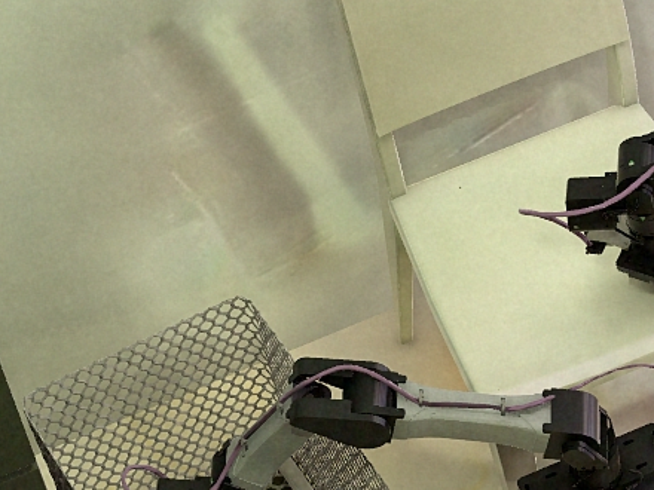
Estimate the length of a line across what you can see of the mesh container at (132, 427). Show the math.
True size ≈ 36.0 cm
Edge pixels: (47, 468), (290, 353)
Apparent size = √((290 - 47)² + (468 - 353)²) = 269 px
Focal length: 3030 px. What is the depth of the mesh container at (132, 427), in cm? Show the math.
Distance from the camera = focal length × true size / apparent size = 3030 × 36.0 / 269 = 405.5 cm
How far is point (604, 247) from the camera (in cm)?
393.0
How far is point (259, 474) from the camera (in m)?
3.864
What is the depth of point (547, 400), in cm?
378.6
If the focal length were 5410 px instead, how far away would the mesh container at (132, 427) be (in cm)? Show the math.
Distance from the camera = focal length × true size / apparent size = 5410 × 36.0 / 269 = 724.0 cm
